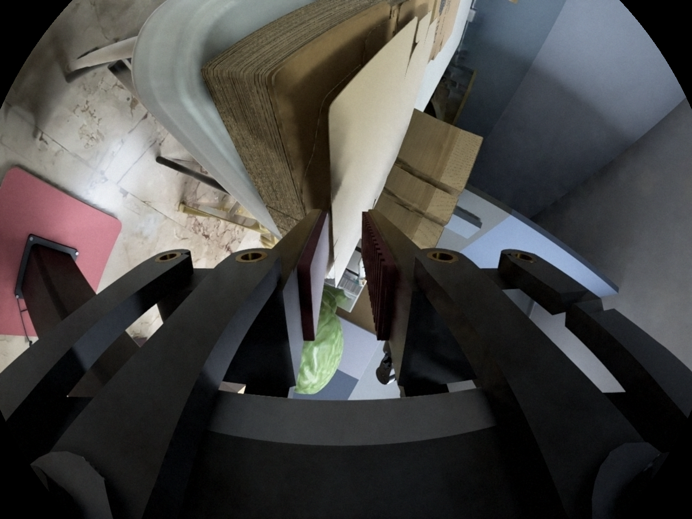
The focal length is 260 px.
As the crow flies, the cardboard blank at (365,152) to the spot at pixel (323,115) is 1.4 inches.
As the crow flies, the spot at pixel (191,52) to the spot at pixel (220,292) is 3.9 inches.
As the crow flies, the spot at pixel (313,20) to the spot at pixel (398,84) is 2.6 inches.
